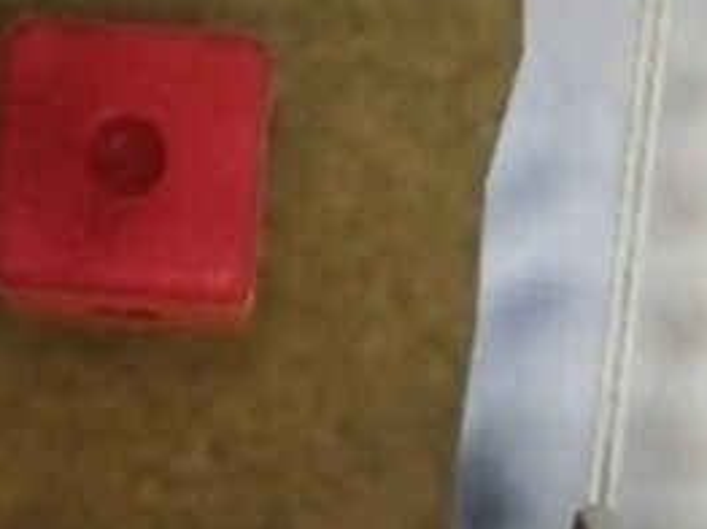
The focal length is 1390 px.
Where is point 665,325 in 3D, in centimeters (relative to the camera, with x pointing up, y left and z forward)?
(-0.9, -4.5, 20.6)

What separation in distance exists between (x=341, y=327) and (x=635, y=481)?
0.05 metres

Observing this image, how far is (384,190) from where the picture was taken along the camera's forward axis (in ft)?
0.67

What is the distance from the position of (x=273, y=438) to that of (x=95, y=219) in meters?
0.05

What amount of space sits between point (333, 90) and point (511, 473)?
0.06 m

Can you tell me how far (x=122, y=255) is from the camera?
16.4 cm

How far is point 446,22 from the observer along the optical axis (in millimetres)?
209

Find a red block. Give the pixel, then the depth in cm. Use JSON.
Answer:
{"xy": [152, 192], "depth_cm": 16.6}

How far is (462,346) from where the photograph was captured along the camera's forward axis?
0.20 m

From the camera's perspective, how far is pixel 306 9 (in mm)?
208

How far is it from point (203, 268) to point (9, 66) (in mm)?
34

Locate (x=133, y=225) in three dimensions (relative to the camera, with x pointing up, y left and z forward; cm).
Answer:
(0.5, 2.6, 16.5)

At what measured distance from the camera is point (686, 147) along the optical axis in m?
0.21

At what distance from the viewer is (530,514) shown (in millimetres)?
198

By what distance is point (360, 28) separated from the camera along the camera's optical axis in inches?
8.19
